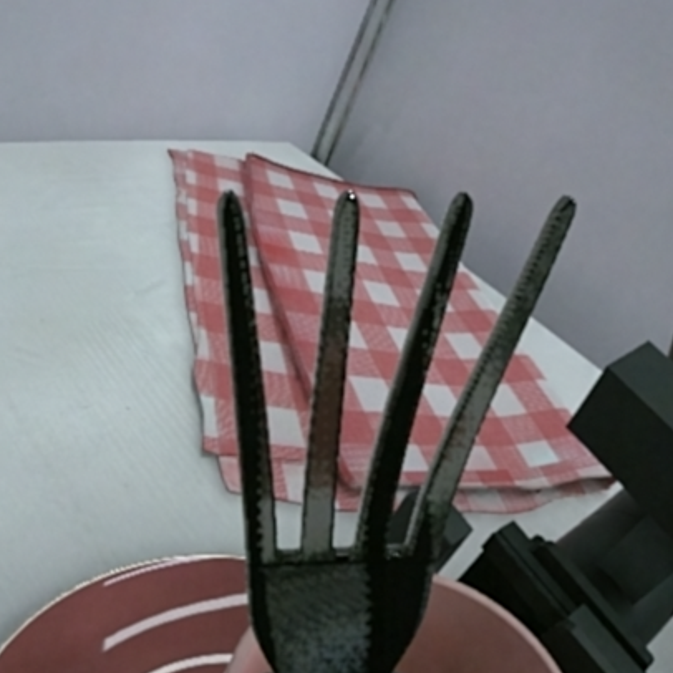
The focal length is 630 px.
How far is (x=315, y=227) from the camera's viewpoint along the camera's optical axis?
59.7cm

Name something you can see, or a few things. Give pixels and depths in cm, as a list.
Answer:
- fork [327,668]: 7.6 cm

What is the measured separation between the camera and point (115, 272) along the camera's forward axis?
429 millimetres

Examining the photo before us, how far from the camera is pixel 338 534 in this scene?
0.32 meters

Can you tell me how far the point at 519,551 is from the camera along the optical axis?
0.563ft

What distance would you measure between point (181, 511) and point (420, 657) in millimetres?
168

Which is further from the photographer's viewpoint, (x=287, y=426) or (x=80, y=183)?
(x=80, y=183)

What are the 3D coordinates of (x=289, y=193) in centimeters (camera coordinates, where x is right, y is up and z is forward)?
(-4.9, 15.0, 64.3)

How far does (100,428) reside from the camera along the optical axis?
315 mm

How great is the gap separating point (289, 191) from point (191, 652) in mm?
504

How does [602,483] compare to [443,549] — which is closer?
[443,549]

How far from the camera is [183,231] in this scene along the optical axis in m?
0.51

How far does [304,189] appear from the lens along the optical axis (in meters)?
0.67

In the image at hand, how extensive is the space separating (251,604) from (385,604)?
1.6 centimetres

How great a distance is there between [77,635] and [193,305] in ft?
0.86

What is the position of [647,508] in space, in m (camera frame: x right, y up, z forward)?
(0.084, -0.048, 0.153)

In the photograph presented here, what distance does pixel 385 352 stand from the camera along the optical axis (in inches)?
18.40
